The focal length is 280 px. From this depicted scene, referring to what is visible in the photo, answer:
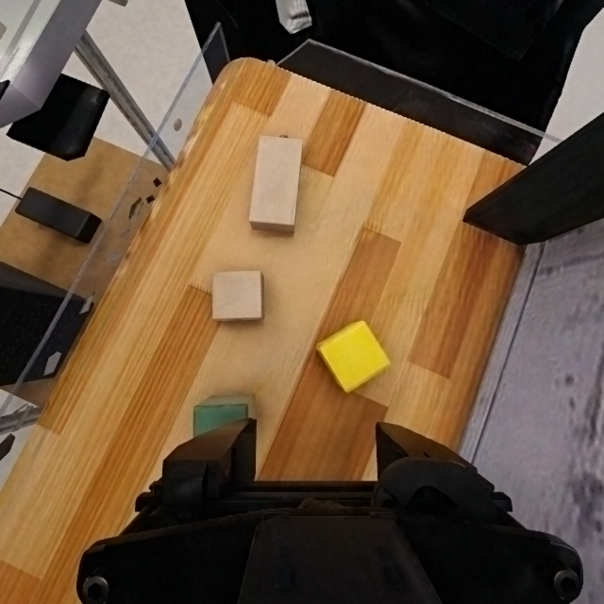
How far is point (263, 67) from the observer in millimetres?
209

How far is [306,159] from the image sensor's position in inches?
7.87

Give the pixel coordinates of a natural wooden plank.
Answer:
(270, 165)

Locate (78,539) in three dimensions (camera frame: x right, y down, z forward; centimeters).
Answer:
(-13.3, 14.2, 16.7)

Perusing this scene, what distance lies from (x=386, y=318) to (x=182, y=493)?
0.488ft

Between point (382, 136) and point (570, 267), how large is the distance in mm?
144

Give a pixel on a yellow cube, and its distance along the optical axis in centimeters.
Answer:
(350, 347), 15.4 centimeters

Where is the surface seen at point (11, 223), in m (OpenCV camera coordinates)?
(-0.602, -0.164, 0.580)

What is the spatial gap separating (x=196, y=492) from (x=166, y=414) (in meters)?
0.122

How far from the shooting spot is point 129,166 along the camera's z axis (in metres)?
0.600

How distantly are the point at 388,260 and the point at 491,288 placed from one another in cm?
7.2

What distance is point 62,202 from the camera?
0.549m

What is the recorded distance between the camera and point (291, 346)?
0.183 meters

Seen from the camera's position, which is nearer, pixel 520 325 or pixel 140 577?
pixel 140 577

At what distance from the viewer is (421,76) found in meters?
0.309

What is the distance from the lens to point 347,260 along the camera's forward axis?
7.52 inches

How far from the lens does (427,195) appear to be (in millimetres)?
198

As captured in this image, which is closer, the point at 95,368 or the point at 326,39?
the point at 95,368

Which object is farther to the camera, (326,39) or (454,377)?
(326,39)

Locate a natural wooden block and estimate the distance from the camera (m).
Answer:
[235,290], 0.172 m
